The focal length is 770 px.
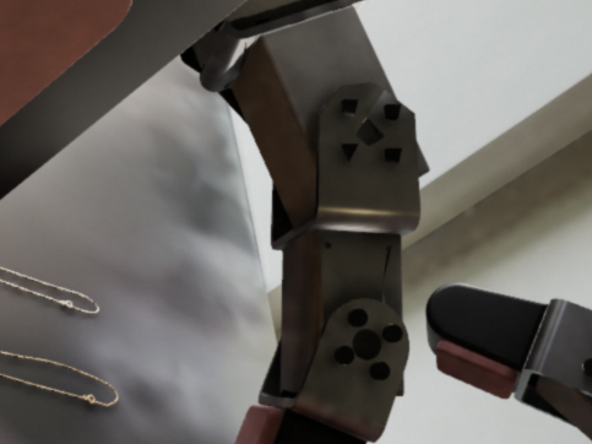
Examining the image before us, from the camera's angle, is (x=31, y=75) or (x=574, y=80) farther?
(x=574, y=80)

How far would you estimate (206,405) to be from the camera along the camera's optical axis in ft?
1.597

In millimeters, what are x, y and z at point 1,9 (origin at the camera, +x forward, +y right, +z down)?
(125, -49, -35)

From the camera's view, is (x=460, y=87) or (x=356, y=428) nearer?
(x=356, y=428)

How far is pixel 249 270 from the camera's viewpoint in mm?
616

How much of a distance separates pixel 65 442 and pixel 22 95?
285mm

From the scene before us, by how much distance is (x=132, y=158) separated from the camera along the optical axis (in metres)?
0.576

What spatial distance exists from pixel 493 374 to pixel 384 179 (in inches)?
2.37

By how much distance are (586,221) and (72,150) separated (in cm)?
34.8

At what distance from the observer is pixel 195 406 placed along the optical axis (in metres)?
0.478

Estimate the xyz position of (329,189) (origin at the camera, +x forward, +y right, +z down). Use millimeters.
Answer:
(161, 7, -7)

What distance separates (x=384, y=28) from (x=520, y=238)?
0.237 m

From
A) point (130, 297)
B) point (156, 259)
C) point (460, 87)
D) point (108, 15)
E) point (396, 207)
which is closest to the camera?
point (108, 15)

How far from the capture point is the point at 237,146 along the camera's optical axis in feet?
2.364

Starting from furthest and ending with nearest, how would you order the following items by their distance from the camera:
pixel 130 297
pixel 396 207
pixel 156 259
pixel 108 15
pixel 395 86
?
pixel 395 86
pixel 156 259
pixel 130 297
pixel 396 207
pixel 108 15

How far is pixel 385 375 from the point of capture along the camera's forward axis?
0.157m

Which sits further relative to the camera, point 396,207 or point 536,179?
point 536,179

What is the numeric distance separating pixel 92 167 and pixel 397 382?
41.2cm

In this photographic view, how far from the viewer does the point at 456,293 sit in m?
0.198

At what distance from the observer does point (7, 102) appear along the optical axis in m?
0.147

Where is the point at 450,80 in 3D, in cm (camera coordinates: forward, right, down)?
(58.5, 11.7, -10.7)

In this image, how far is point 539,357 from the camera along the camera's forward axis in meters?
0.182

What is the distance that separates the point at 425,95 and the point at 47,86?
47.3cm
